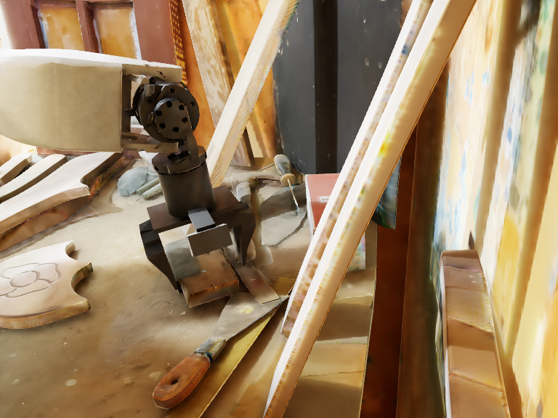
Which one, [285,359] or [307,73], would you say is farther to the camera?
[307,73]

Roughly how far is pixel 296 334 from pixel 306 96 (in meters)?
0.564

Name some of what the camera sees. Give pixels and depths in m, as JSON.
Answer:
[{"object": "carved wooden ornament", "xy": [33, 286], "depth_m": 0.670}, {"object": "leaning wooden slat", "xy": [440, 17], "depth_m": 0.266}, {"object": "long wooden slat", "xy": [237, 110], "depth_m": 0.735}, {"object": "orange handled scraper", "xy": [166, 394], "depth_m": 0.440}]

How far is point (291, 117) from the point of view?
94.5 centimetres

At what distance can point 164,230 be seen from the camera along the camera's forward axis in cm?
56.2

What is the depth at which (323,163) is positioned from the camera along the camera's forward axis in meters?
0.863

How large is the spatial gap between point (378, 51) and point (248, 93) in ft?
0.636

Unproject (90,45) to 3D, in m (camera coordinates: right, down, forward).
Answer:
(-0.372, -0.324, 0.988)

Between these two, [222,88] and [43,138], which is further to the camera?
[222,88]

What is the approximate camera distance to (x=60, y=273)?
2.273 feet

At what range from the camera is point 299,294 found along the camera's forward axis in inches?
19.68

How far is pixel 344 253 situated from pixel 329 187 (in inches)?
15.54

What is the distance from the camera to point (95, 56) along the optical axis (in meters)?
0.514

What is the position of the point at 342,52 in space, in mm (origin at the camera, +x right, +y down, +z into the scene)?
(94, -231, 738)

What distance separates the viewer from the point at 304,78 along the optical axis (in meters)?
0.867

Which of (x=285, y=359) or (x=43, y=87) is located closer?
(x=285, y=359)

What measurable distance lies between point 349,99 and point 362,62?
0.062 metres

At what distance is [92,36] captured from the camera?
99.2 centimetres
